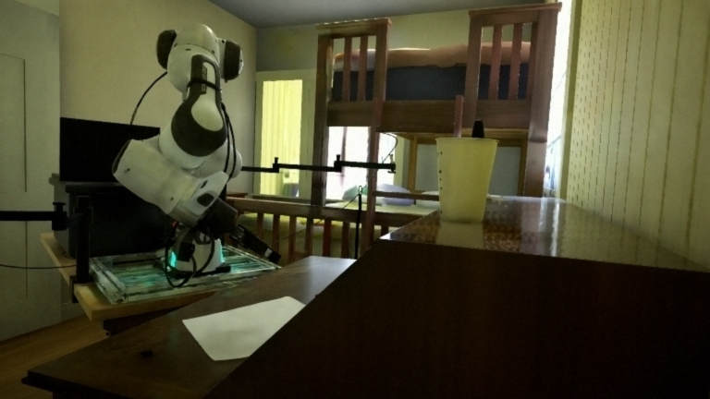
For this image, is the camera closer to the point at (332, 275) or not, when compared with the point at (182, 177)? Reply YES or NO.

NO.

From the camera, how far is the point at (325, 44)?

202.8 cm or so.

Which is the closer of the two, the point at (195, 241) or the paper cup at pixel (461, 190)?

The closer one is the paper cup at pixel (461, 190).

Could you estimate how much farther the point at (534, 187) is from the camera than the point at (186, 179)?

Around 93.6 cm deeper.

